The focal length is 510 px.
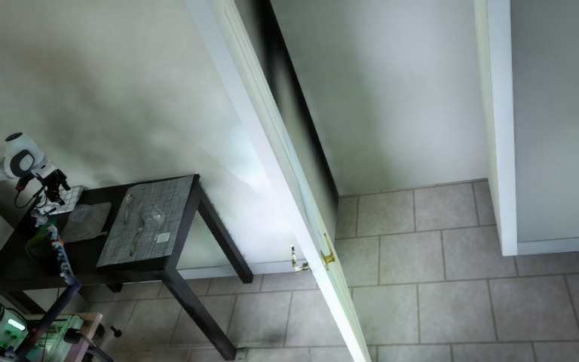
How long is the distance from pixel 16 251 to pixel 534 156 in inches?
85.83

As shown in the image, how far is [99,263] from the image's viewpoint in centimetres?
199.7

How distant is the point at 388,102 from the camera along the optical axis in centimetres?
243.6

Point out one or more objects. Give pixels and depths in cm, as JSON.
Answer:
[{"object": "grey pot holder", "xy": [71, 231], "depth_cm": 219.6}, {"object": "grey placemat", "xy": [177, 197], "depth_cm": 214.7}, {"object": "clear stemless glass", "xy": [157, 219], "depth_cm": 197.4}]

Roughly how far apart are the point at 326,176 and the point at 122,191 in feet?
3.41

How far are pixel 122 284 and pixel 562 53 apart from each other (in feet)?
8.13

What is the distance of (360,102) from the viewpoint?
2.46 meters

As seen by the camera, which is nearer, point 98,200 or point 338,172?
point 98,200

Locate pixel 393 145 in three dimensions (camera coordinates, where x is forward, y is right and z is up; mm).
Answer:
(2619, 538, 180)

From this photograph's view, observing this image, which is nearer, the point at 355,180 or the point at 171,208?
the point at 171,208

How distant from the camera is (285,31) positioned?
2252 mm

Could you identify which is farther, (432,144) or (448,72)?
(432,144)

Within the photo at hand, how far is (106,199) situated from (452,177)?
68.90 inches

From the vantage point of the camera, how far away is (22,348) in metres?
1.24

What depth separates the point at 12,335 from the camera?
1.75m

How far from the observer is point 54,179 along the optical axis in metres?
2.06

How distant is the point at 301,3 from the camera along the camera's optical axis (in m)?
2.15

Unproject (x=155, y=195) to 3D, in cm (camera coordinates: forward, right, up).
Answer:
(220.7, -58.1, -6.4)
